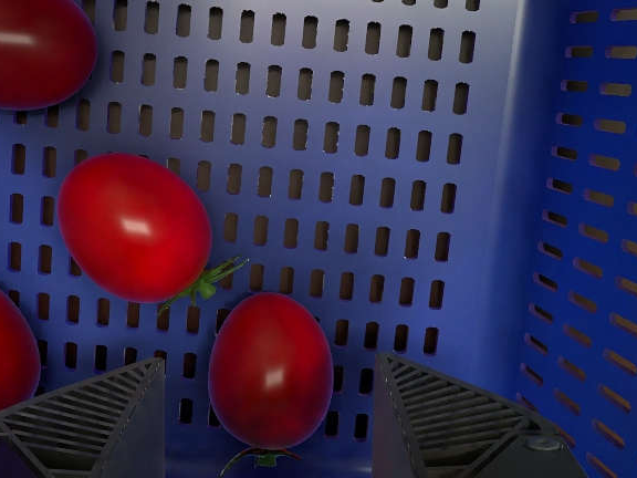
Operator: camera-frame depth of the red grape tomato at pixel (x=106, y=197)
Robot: 200 mm
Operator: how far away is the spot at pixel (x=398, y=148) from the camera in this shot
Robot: 229 mm
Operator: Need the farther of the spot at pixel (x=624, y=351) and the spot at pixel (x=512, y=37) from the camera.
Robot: the spot at pixel (x=512, y=37)
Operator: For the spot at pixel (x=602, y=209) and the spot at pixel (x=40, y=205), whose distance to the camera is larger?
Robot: the spot at pixel (x=40, y=205)
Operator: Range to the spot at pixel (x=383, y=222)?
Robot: 231 mm
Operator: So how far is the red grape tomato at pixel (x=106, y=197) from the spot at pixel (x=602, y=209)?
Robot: 103 mm
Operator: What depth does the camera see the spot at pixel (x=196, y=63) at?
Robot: 223 mm
